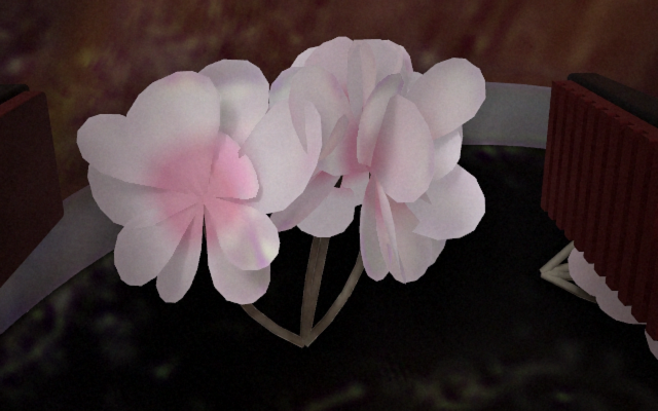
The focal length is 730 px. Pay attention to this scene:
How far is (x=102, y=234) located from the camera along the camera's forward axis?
0.484 ft

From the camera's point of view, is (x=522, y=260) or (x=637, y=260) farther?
(x=522, y=260)

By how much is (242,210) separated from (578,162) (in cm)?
5.5

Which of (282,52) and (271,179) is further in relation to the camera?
(282,52)

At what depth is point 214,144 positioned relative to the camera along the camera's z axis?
12.5 centimetres

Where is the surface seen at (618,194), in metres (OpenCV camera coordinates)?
(0.036, -0.001, 0.090)

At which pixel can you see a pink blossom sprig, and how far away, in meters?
(382, 129), 0.131 meters

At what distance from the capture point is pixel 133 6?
15.3cm

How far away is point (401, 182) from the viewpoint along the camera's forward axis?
12.7cm

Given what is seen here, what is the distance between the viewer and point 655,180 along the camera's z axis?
8.0 centimetres

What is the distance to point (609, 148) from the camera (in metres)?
0.093

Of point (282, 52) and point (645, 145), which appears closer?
point (645, 145)

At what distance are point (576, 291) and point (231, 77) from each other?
0.085 meters

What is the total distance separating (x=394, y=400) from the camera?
0.497 feet

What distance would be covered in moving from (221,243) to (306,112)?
26 millimetres

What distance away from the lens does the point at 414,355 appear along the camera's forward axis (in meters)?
0.153

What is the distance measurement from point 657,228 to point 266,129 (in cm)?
6.5

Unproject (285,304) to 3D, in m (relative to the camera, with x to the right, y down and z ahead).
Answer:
(-0.009, 0.021, 0.151)
